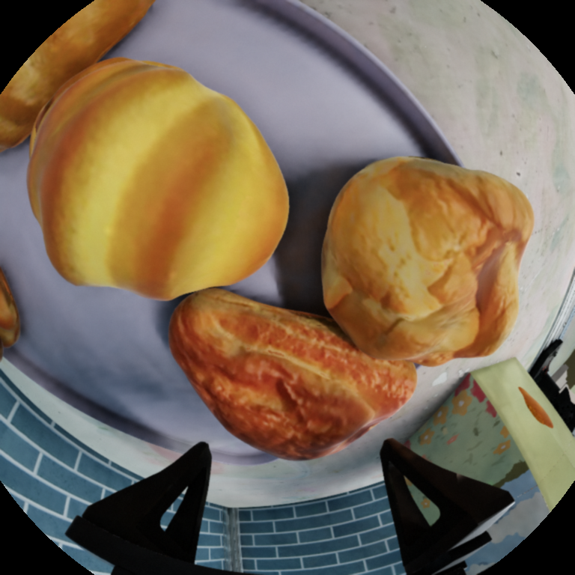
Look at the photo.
Of point (25, 324) and point (115, 412), the lower depth value goes to point (25, 324).
The distance from the camera to point (323, 99) is sixty-three millimetres.
Relative to point (311, 247), point (369, 463) is further back by one hundred eighty-nine millimetres.
The reddish brown bread located at (309, 391) sits seventy-nine millimetres from the camera.
The straight-line distance between point (502, 448) and the reddish brown bread located at (309, 391) is two hundred six millimetres.
In the real scene, point (115, 412) and point (25, 324) are separated by one hundred one millimetres, point to point.
